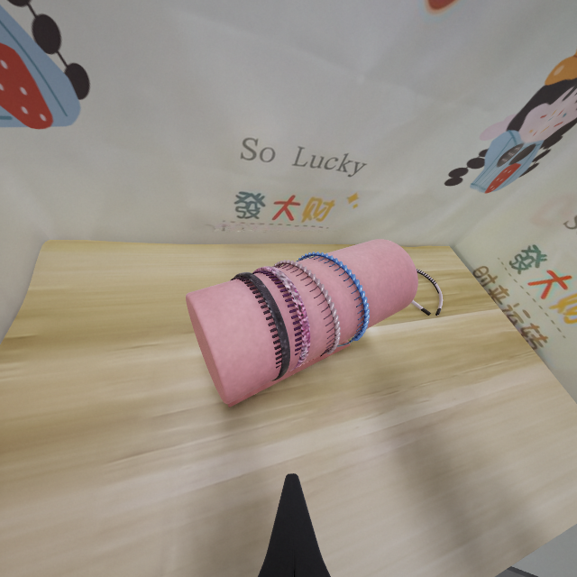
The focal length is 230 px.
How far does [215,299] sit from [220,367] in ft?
0.188

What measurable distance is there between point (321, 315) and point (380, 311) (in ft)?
0.307

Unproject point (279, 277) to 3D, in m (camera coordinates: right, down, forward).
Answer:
(-0.009, -0.011, 0.228)

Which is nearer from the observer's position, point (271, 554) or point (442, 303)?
point (271, 554)

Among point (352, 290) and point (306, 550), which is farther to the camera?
point (352, 290)

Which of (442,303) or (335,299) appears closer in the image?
(335,299)

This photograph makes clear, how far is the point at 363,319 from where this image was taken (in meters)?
0.264

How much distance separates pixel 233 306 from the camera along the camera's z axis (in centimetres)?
20.0

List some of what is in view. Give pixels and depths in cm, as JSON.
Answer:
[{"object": "blue headband", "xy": [358, 337], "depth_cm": 27.3}, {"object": "silver comb headband", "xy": [308, 273], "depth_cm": 23.7}, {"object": "black toothed headband", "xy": [284, 337], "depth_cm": 20.4}, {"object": "pink headband display stand", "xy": [242, 357], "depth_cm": 19.0}, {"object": "mottled pink headband", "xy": [297, 304], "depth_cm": 21.4}]

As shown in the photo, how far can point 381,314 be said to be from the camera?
28.4cm

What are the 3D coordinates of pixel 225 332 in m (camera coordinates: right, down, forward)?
(-0.051, 0.036, 0.188)

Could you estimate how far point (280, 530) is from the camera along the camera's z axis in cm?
7.0

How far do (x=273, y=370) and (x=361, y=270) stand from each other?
14.7 cm

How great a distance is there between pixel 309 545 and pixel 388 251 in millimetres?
290

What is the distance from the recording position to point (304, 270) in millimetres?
240

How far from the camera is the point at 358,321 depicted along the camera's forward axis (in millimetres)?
259

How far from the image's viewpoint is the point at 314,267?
256mm

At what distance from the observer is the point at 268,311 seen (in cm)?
20.5
